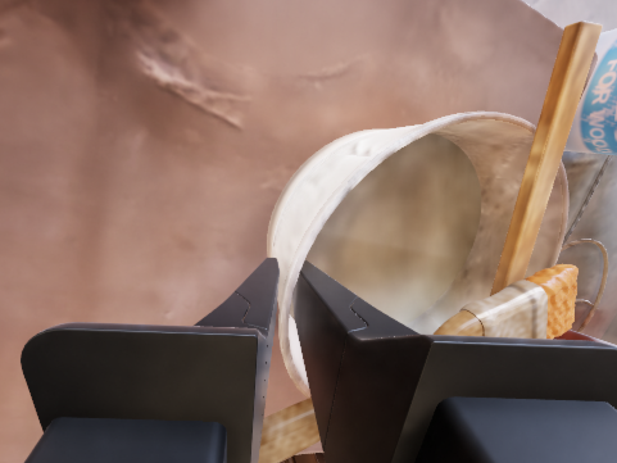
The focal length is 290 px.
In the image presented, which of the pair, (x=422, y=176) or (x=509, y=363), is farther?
(x=422, y=176)

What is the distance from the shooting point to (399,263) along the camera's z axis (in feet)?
0.53

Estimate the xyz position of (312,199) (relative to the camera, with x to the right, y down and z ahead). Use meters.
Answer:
(-0.001, -0.012, 0.108)

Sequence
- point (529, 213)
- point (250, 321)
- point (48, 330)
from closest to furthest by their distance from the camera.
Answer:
point (48, 330) → point (250, 321) → point (529, 213)

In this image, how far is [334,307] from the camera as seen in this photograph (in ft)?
0.23

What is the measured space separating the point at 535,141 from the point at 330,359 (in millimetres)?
106

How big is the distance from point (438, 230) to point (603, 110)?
0.82 m

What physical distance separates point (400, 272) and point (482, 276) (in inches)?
1.77

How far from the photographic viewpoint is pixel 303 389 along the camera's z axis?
106 mm

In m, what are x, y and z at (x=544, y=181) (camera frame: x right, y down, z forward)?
(0.080, -0.018, 0.120)

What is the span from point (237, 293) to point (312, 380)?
33 millimetres

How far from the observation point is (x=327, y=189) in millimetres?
102

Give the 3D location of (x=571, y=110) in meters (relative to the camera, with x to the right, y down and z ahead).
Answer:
(0.084, -0.040, 0.114)

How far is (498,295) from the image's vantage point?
12.3 cm

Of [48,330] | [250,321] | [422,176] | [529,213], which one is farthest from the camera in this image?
[422,176]

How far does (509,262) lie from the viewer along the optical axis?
0.419 feet

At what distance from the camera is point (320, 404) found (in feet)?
0.25

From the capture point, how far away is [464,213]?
171mm

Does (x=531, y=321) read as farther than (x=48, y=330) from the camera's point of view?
Yes

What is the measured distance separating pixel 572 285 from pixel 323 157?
0.11 meters

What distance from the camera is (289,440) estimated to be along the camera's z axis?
9.9 cm

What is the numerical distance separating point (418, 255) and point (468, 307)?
0.05 meters

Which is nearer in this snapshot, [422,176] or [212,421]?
[212,421]
